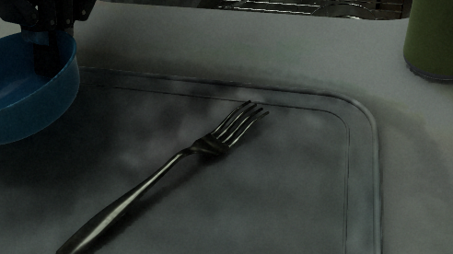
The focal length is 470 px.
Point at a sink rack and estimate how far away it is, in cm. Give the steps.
Position in the image: (377, 5)
Edge pixels: (336, 3), (403, 9)
Size in pixels = √((403 - 336)² + (9 - 3)²) = 67 px
True size ≈ 12.1 cm
Depth = focal length · true size / size in pixels = 470 · 12.1 / 67 = 84.9 cm
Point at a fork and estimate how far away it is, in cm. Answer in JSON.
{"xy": [202, 147], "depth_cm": 33.4}
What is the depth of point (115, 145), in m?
0.356
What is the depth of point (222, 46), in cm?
43.4
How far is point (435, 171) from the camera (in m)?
0.312
